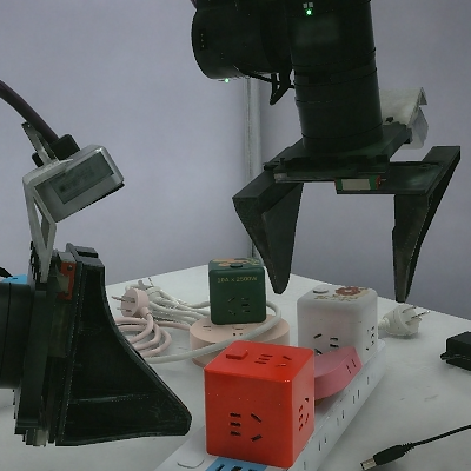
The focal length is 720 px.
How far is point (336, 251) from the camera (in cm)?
108.1
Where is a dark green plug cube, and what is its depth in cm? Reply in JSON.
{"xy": [227, 303], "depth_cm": 72.8}
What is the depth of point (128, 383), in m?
0.409
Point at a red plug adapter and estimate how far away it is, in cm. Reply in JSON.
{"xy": [253, 404], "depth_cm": 45.1}
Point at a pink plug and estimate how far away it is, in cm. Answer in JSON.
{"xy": [331, 363], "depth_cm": 53.8}
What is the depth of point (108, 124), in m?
1.051
